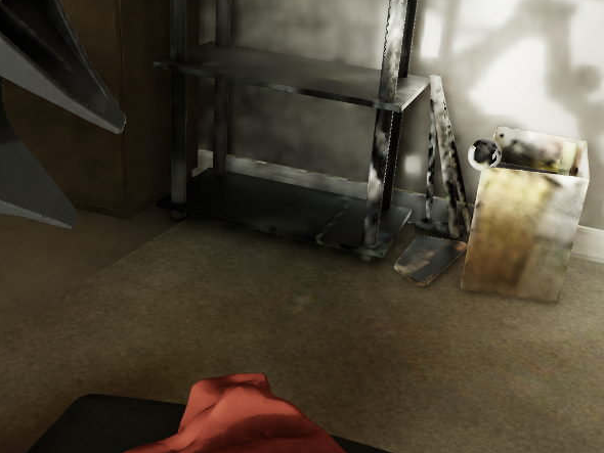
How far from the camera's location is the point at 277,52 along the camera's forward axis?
2.066 m

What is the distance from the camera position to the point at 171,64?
1.853 metres

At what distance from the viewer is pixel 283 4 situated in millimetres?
2043

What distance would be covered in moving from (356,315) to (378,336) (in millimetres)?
91

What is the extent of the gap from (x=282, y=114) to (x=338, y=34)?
0.902 ft

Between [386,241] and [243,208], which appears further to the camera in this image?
[243,208]

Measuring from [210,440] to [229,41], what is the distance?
1819 millimetres

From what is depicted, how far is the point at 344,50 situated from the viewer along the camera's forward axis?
2029 millimetres

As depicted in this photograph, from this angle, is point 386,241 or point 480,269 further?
point 386,241

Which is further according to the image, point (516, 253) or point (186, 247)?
point (186, 247)

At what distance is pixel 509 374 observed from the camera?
1.478m

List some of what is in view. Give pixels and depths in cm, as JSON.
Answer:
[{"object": "carton", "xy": [524, 238], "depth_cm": 171.3}, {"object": "flat dark slab", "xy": [423, 256], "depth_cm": 191.5}, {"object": "tall shelves", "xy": [301, 209], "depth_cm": 204.2}]

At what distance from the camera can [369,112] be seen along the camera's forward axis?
81.36 inches

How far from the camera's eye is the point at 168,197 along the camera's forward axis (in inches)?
80.51

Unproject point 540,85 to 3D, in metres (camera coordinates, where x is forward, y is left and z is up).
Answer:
(1.885, -0.584, 0.346)

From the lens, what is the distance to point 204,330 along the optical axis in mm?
1552

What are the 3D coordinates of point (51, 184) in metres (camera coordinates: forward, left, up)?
(0.446, 0.141, 0.023)

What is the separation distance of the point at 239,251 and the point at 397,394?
2.112ft
